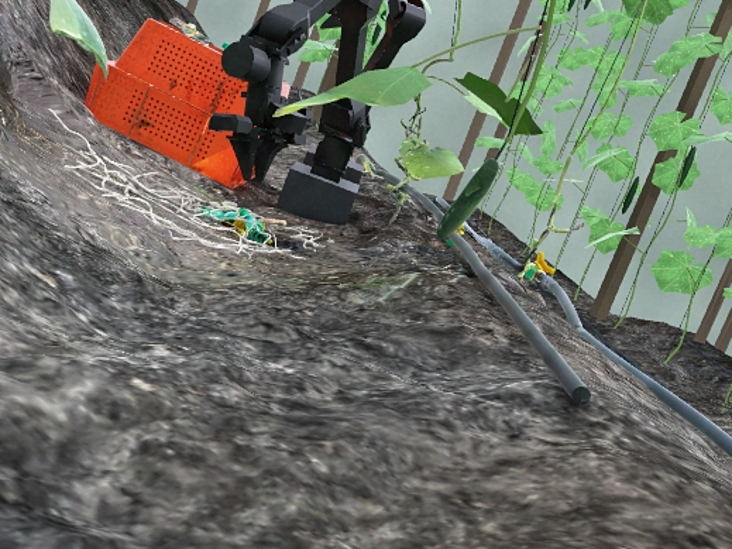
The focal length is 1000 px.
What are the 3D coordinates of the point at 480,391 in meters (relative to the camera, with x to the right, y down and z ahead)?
(0.112, 0.115, 1.006)

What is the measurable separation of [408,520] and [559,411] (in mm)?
270

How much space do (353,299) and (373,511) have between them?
57.3 centimetres

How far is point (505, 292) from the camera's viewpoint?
1349 millimetres

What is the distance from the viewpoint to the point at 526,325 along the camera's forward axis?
3.896ft

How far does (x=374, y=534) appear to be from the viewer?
2.327ft

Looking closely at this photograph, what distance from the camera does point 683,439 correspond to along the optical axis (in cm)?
99.2

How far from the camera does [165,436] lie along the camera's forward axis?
72.7cm

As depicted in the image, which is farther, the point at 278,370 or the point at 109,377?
the point at 278,370

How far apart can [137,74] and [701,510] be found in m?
1.593

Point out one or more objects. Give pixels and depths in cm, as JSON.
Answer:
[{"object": "grey pipe", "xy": [563, 377], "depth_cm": 100.1}]

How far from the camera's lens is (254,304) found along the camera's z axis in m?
1.163

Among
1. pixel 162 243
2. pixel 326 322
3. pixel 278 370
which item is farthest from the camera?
pixel 162 243

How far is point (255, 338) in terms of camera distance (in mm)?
1069

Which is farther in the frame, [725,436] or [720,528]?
[725,436]

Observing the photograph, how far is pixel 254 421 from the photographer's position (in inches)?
31.62

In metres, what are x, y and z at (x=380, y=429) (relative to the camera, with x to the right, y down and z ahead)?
(0.011, 0.128, 0.848)

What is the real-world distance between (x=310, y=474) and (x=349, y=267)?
81.5cm
